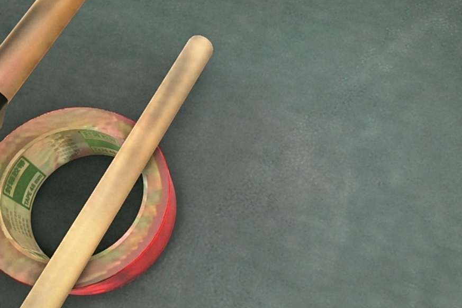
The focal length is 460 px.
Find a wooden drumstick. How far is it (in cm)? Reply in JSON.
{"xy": [80, 246], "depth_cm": 22.6}
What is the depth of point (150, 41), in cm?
33.6
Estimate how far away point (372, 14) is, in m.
0.365
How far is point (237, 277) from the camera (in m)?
0.285
